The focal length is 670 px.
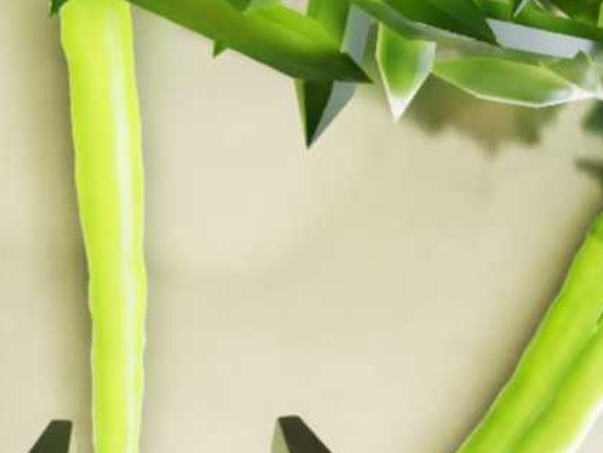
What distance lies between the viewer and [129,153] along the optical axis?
0.483ft

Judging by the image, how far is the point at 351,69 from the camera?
108 millimetres

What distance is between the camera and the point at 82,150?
0.143m

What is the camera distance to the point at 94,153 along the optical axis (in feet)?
0.469

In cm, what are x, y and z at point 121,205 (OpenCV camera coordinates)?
(-4.1, -0.5, 15.0)

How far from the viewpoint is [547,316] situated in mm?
210

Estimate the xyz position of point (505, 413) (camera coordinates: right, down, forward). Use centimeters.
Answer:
(7.0, 6.3, 21.4)

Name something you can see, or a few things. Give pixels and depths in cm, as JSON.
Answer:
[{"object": "long green vegetable", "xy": [108, 100], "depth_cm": 13.9}]

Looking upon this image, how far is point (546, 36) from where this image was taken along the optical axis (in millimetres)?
127

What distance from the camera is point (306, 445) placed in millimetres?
116

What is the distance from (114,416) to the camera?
0.176 meters
